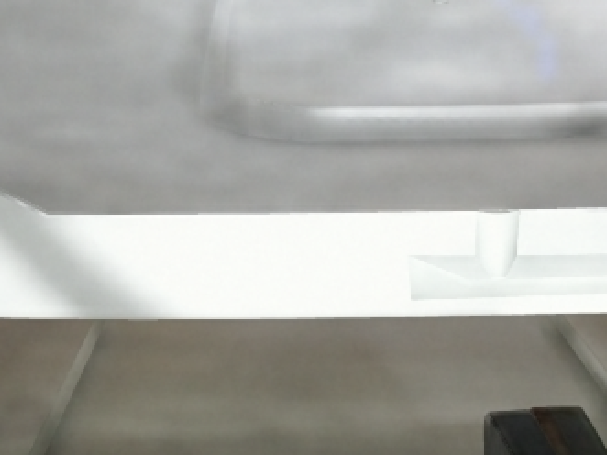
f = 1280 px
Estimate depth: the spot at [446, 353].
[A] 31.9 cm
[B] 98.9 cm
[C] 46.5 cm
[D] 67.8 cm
C
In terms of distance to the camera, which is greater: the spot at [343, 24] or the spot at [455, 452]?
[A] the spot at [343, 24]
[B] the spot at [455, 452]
B
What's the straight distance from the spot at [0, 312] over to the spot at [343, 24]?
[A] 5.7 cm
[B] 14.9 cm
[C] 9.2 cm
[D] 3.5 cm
B
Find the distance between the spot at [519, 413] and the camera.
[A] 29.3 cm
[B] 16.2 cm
B
